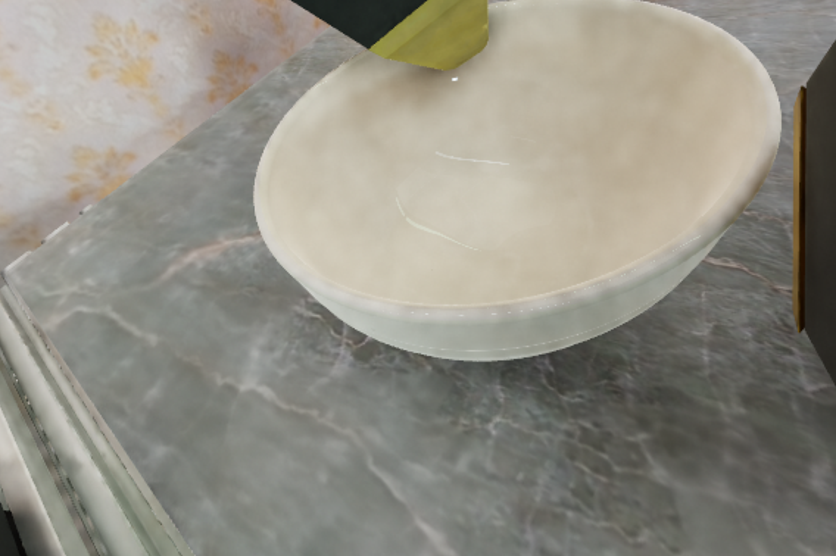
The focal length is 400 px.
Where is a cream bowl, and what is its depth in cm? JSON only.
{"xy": [378, 197], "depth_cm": 15.0}
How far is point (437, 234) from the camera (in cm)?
14.6
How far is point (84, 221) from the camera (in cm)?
24.1
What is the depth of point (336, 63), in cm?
28.5
